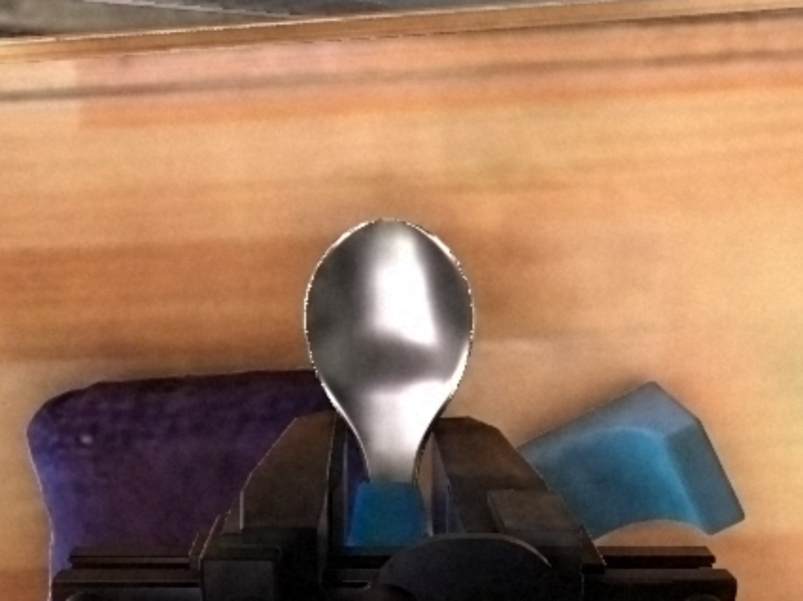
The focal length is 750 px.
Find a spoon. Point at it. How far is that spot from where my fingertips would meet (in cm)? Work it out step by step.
Where the fingertips would meet: pixel (388, 469), depth ≈ 15.6 cm
Spoon: pixel (393, 290), depth ≈ 13.9 cm
Forward = object depth − fingertip depth = 13.9 − 15.6 = -1.7 cm
Right of the fingertips ≈ 0.0 cm
Down from the fingertips ≈ -3.8 cm
Straight-line distance = √(forward² + right² + down²) = √((-1.7)² + 0.0² + (-3.8)²) = 4.2 cm
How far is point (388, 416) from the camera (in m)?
0.144
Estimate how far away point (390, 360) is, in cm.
14.3
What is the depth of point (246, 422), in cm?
18.6
